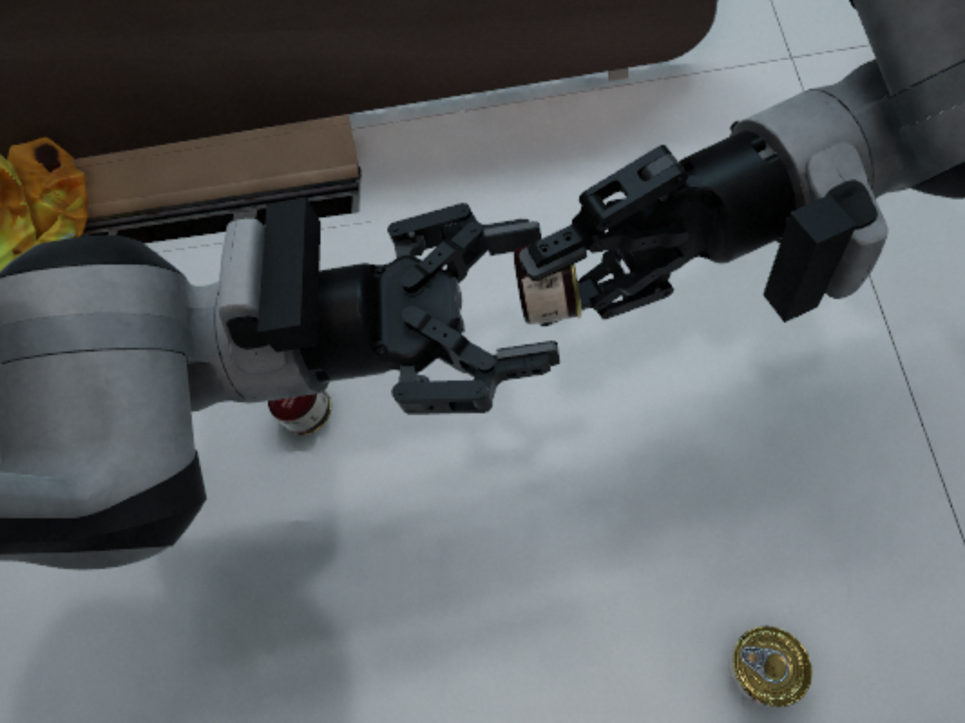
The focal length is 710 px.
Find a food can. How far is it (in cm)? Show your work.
Position in the image: (779, 680)
Opposite edges: (743, 695), (798, 640)
Size in pixels = √((798 - 743)² + (695 - 640)²) = 78 px
True size ≈ 5.6 cm
Depth = focal length · true size / size in pixels = 710 · 5.6 / 78 = 51.0 cm
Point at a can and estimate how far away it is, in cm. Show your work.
Position in the image: (553, 290)
Opposite edges: (518, 287), (577, 278)
Size in pixels = √((577 - 518)² + (287 - 278)²) = 60 px
True size ≈ 3.7 cm
Depth = focal length · true size / size in pixels = 710 · 3.7 / 60 = 43.8 cm
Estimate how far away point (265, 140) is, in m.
0.834
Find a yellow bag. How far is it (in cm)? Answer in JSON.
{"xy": [22, 200], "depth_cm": 81.5}
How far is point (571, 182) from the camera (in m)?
0.777
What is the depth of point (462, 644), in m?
0.583
